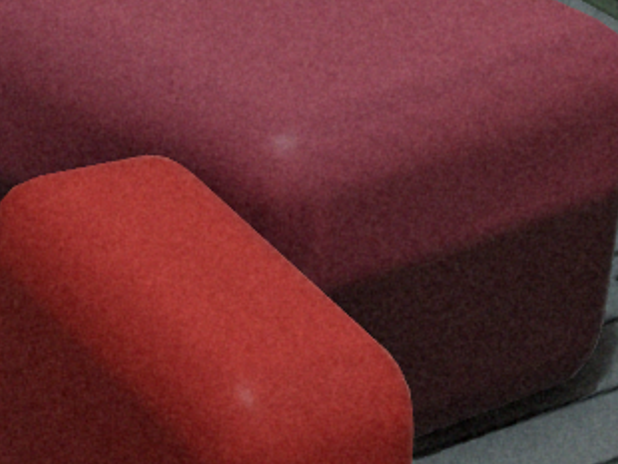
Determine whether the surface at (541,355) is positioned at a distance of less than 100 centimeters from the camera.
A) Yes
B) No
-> A) Yes
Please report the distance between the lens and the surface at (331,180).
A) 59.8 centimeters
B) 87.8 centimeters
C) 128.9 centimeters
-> A) 59.8 centimeters
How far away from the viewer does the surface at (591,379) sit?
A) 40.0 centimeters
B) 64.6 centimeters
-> B) 64.6 centimeters
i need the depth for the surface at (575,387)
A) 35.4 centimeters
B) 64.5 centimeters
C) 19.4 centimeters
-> B) 64.5 centimeters
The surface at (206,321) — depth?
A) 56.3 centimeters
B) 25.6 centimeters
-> A) 56.3 centimeters
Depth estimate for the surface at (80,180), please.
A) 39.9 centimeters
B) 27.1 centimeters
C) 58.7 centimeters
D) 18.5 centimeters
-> C) 58.7 centimeters
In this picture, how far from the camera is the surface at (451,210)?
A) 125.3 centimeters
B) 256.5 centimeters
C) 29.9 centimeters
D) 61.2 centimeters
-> D) 61.2 centimeters
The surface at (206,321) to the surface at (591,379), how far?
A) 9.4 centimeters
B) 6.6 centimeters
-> A) 9.4 centimeters
